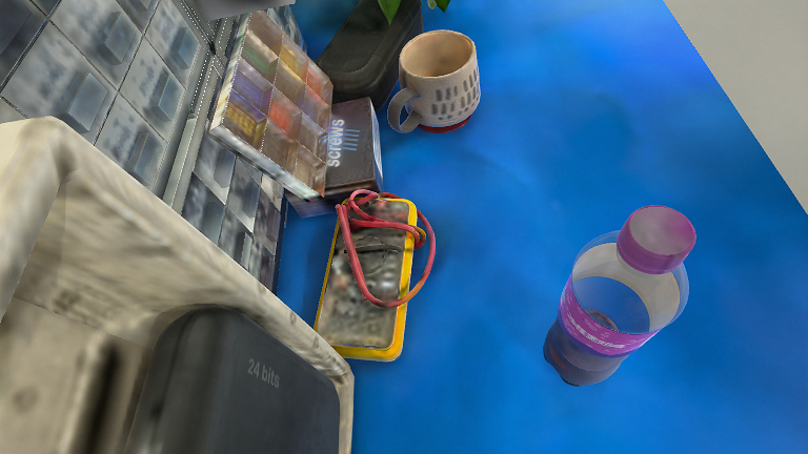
### I need the width of the beige mug. (Unit: meters)
around 0.098 m

### checking depth order, the beige mug or the clear parts box at column 275, row 96 nearer the camera?
the clear parts box

### What distance separates the plastic drink bottle at column 594, row 307 from the camera? (Unit: meters)
around 0.230 m

